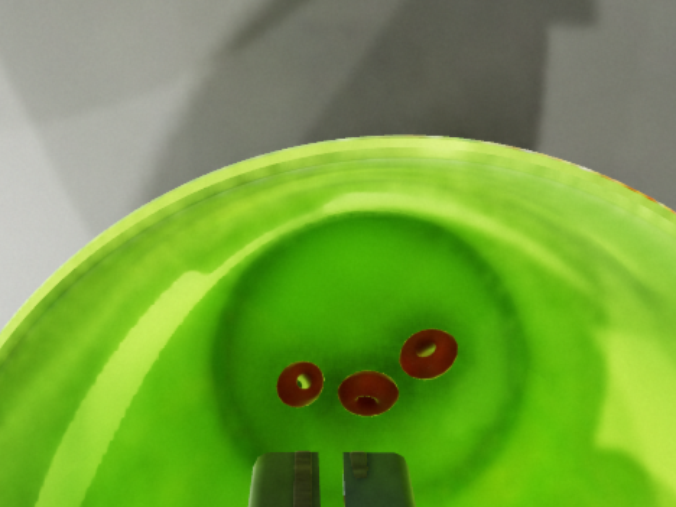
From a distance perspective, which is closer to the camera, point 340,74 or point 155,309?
point 155,309

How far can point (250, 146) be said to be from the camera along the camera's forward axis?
235 mm

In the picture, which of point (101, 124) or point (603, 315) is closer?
point (603, 315)

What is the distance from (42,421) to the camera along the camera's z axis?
0.514ft

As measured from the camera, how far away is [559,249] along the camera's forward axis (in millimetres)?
184

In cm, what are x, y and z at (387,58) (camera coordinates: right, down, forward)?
(0.8, -3.0, 23.4)

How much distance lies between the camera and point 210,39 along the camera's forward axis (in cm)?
23.3

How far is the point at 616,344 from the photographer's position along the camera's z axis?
191mm

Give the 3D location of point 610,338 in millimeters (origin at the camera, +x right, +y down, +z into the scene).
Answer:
(35, 11, 193)

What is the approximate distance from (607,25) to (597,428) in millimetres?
65

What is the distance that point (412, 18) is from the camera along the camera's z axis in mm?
233

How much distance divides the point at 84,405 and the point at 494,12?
97 millimetres

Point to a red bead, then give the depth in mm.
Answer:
(379,400), 228 mm

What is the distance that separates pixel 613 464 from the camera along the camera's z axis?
0.199 m

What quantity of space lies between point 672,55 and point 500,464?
6.9 centimetres

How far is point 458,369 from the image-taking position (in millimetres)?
237

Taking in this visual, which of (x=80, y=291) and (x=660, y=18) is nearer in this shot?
(x=80, y=291)

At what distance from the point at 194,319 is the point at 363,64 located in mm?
49
